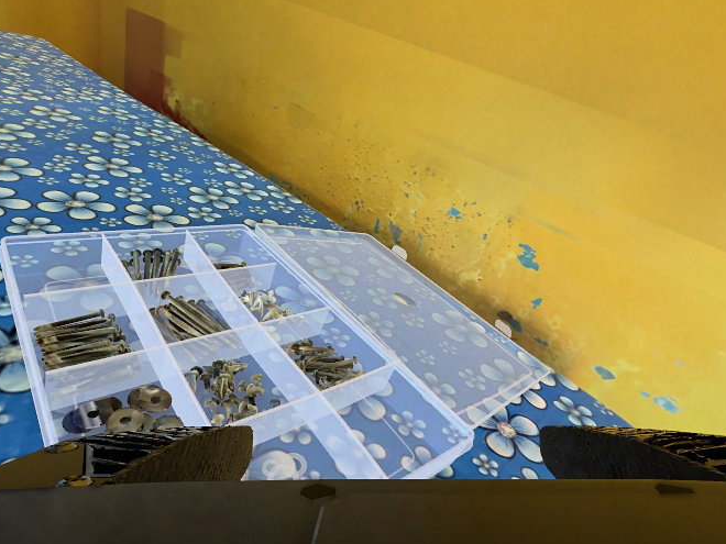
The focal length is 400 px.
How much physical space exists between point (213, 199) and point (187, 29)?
1.733 feet

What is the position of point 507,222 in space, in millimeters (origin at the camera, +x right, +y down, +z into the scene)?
(229, -79, 632)

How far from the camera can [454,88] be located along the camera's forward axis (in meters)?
0.61

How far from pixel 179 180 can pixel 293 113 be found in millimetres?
316

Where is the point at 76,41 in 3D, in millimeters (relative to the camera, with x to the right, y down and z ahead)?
(-678, -549, 967)

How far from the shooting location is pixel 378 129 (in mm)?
684

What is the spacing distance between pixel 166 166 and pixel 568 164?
1.816 ft

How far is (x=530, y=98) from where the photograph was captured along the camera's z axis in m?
0.57

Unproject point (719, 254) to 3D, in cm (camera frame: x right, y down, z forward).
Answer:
(46.8, -2.4, 51.9)

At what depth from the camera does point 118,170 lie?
484 mm

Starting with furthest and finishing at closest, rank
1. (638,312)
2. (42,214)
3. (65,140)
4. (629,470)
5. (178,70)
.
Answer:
(178,70) > (638,312) > (65,140) > (42,214) > (629,470)

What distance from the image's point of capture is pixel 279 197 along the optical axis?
567mm

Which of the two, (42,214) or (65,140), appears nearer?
(42,214)

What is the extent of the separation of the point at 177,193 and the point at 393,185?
35.7 cm

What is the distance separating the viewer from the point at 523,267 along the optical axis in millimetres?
642

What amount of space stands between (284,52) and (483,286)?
1.785 feet

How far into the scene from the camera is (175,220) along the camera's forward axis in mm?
426

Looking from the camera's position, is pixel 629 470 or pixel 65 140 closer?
pixel 629 470

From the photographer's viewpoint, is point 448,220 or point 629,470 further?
point 448,220

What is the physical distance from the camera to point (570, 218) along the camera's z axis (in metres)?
0.59

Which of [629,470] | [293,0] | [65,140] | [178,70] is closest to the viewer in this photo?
[629,470]

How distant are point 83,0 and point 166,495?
4.100 feet

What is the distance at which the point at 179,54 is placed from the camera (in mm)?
834
